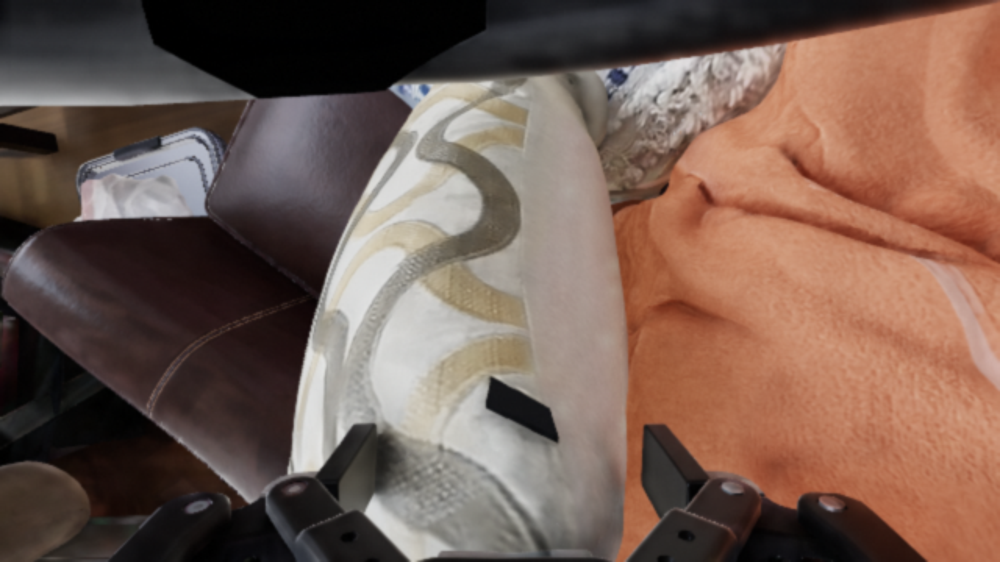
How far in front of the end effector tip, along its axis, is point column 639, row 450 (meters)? 0.120 meters
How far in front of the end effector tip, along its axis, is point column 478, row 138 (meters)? 0.148 meters
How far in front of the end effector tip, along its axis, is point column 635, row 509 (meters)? 0.109 meters
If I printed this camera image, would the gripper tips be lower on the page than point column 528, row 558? no
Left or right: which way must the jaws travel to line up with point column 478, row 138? left
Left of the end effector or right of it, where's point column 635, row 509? right
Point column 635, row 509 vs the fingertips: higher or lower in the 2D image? lower
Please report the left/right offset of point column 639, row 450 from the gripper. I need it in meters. right 0.083 meters
